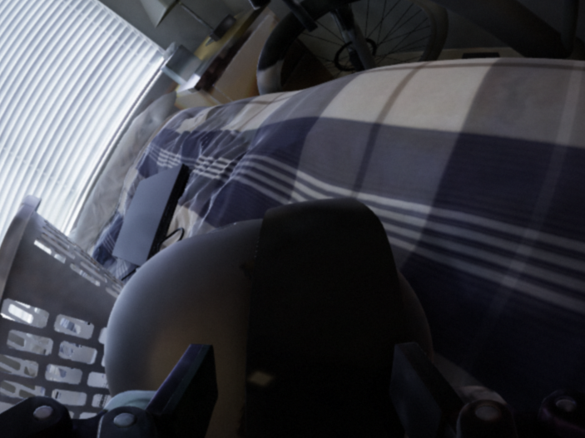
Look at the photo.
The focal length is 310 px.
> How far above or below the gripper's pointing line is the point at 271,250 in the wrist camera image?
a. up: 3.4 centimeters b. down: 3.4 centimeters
a
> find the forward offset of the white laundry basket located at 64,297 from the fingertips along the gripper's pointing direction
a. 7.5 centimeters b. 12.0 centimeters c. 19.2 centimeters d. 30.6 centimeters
c
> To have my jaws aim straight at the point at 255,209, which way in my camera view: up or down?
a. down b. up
b
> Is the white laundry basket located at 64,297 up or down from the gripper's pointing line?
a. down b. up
a
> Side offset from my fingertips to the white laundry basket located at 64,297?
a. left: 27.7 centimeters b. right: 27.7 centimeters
a
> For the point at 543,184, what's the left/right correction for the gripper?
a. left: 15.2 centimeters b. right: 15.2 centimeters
b
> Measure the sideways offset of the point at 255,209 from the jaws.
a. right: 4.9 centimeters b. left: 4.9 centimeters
b
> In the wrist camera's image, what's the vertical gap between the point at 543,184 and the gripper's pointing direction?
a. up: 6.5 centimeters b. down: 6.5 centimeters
a
